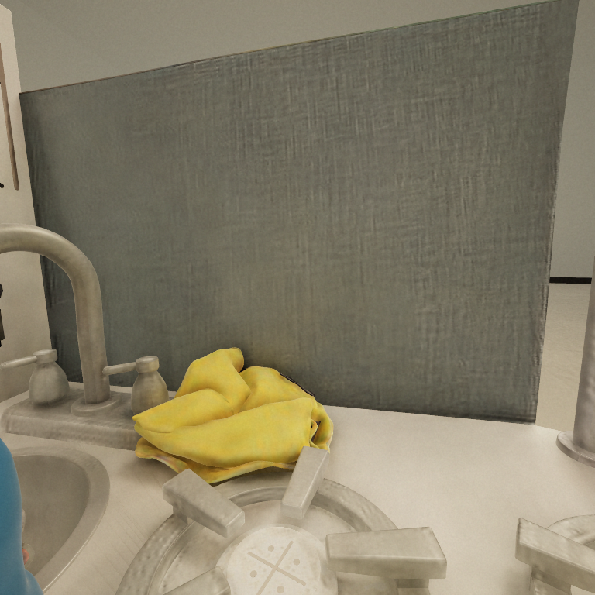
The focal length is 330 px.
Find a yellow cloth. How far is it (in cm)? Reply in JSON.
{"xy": [215, 390], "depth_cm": 24.7}
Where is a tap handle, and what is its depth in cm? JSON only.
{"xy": [154, 385], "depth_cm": 26.1}
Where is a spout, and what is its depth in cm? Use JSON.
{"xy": [77, 263], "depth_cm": 24.9}
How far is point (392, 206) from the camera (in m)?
0.270
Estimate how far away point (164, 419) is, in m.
0.214
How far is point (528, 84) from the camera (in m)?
0.238
